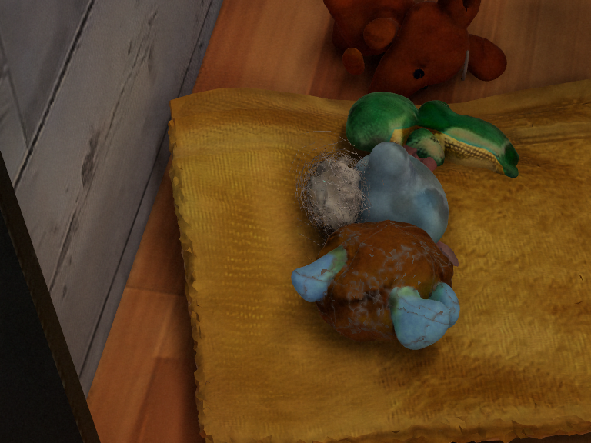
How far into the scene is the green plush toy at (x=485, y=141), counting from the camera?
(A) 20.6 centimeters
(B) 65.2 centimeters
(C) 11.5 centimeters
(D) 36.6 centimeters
B
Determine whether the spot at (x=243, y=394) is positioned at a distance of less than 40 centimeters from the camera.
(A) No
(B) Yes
A
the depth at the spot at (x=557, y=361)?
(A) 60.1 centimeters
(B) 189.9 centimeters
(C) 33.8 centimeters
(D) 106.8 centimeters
A
